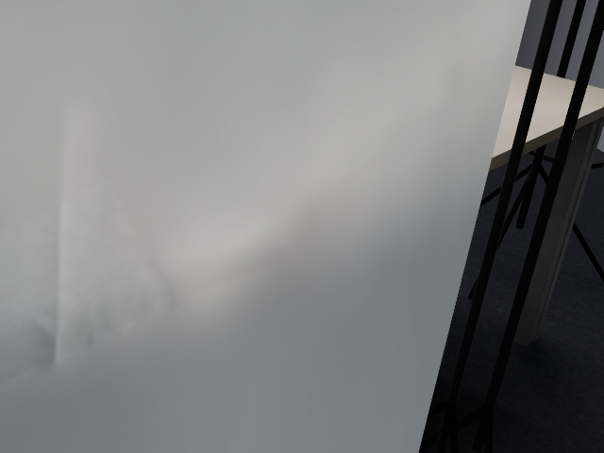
### Distance of point x=546, y=132 from camera < 80 cm? True or false?
False

### Compute the depth of point x=440, y=447 in camera coordinates. Use centimeters.
Its depth is about 141 cm.

### Determine the distance from point x=546, y=132 to point x=440, y=447. Use centimeters.
About 64 cm.

### Can you tell how far point x=434, y=439 is from the camera? Use centimeters.
I'd say 151 cm.

### Say how far point x=493, y=381 is from point x=453, y=392. Use centimeters.
~7 cm

### How far does the camera sit from point x=498, y=363? Use centimeters.
It's about 139 cm away.

### Range to point x=493, y=381? Use centimeters.
Approximately 140 cm.

